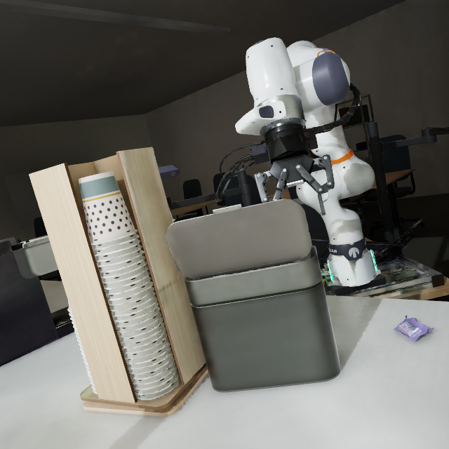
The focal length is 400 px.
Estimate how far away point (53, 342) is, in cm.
121.8
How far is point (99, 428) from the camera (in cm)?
71.8
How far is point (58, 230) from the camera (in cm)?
70.3
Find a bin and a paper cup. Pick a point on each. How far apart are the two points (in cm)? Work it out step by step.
Bin: pixel (244, 283), depth ~ 68.5 cm
Paper cup: pixel (106, 203), depth ~ 67.6 cm
Difference across the image ~ 26.8 cm
Depth difference = 68.5 - 67.6 = 0.9 cm
Straight-line distance = sqrt(difference across the image**2 + depth difference**2) = sqrt(26.8**2 + 0.9**2) = 26.8 cm
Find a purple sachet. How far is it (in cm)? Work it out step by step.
Position in the image: (407, 329)
Opposite edges: (409, 337), (417, 321)
Apparent span = sqrt((417 - 409)**2 + (337 - 321)**2) = 18 px
True span ~ 3.5 cm
Distance = focal length * true span / apparent span = 400 * 3.5 / 18 = 77.8 cm
